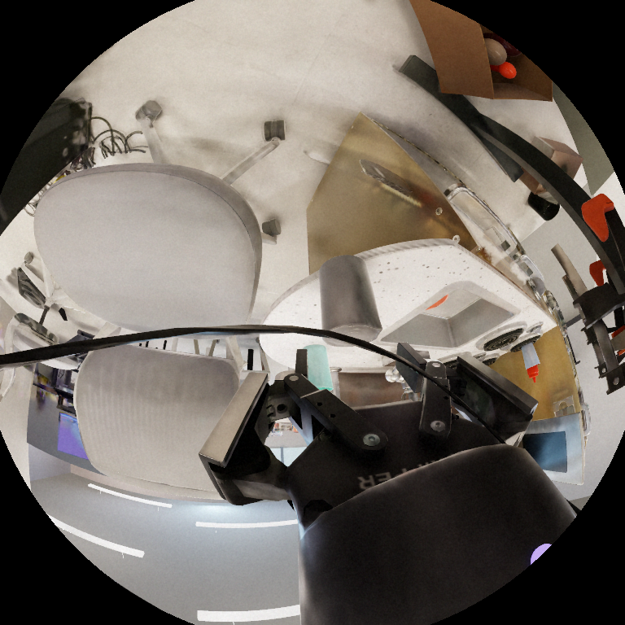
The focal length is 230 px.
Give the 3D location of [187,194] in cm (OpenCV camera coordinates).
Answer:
(-14.4, -13.5, 21.3)

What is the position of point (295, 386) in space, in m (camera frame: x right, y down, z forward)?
(-0.008, 0.035, 0.107)

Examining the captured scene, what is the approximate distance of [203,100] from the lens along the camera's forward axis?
373mm

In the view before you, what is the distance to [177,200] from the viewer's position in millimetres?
214

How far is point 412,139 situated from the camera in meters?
0.507

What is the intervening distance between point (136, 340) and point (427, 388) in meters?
0.107

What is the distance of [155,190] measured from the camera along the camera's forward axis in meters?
0.197

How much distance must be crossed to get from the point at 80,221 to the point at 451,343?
694 millimetres

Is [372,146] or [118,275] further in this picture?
[372,146]

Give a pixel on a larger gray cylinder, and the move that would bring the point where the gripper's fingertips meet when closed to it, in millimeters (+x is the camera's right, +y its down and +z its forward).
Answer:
(352,311), offset (-3, -30, -16)

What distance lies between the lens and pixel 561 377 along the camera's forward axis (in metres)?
0.360

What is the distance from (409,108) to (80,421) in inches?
47.04

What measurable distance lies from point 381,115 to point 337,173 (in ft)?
0.757

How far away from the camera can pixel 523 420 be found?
0.061 meters

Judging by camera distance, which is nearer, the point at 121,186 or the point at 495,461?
the point at 495,461

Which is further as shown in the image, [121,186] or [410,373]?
[121,186]

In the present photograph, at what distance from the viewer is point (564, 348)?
1.202 feet

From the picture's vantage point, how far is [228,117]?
435 millimetres
